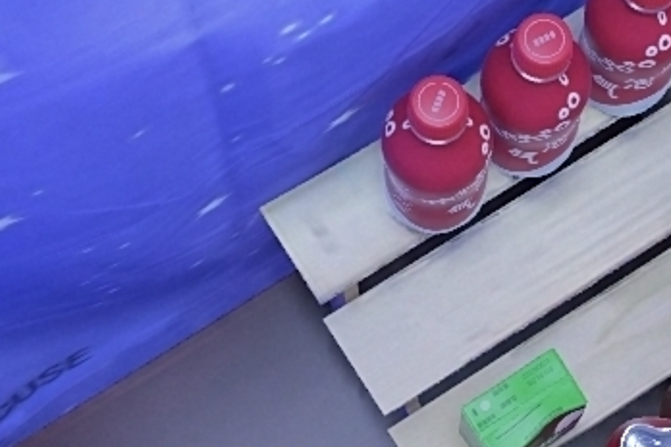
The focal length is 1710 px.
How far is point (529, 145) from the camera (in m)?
0.923
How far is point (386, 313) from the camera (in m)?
1.034
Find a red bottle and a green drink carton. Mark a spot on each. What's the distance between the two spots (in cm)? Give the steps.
Red bottle: at (415, 185), depth ≈ 88.1 cm
Green drink carton: at (509, 434), depth ≈ 97.1 cm
Gap in the image plane ≈ 14.8 cm
Depth gap = 97.1 - 88.1 = 9.0 cm
Distance = √(gap in the image plane² + depth gap²) = √(14.8² + 9.0²) = 17.3 cm
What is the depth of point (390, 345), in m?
1.029
